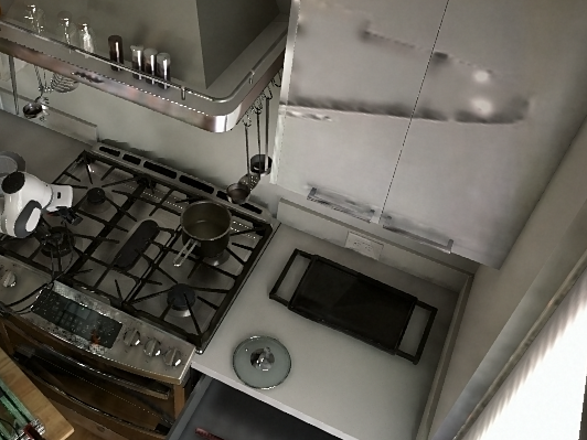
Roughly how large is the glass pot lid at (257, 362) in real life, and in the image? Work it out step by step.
Physical size ≈ 17.3 cm
Endpoints: (232, 362), (291, 362)
Apparent size = 291 - 232 = 59 px
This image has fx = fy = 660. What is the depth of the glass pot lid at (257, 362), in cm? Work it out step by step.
Distance from the camera = focal length * physical size / apparent size = 660 * 17.3 / 59 = 193.5 cm
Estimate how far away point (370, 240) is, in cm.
221.1
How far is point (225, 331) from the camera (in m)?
2.035
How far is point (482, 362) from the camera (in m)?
1.375
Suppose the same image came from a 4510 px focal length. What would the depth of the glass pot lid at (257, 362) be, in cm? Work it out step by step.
Distance from the camera = focal length * physical size / apparent size = 4510 * 17.3 / 59 = 1322.4 cm
